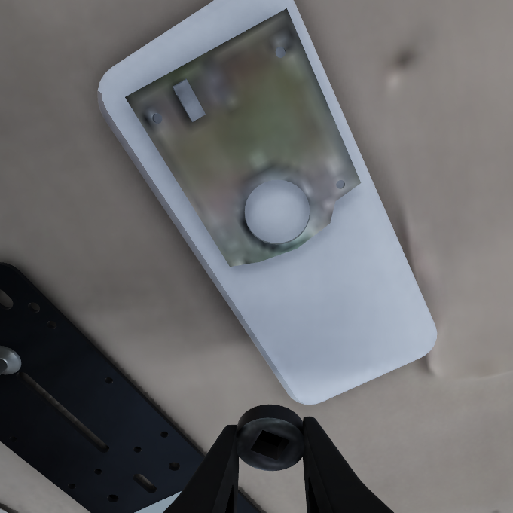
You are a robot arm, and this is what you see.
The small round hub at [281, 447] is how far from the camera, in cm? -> 10.5cm
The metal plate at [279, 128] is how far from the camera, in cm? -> 10.6cm
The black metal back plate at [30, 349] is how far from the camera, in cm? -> 15.9cm
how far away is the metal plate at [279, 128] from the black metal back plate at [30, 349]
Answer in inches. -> 5.6in
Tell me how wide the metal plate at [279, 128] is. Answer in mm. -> 50mm
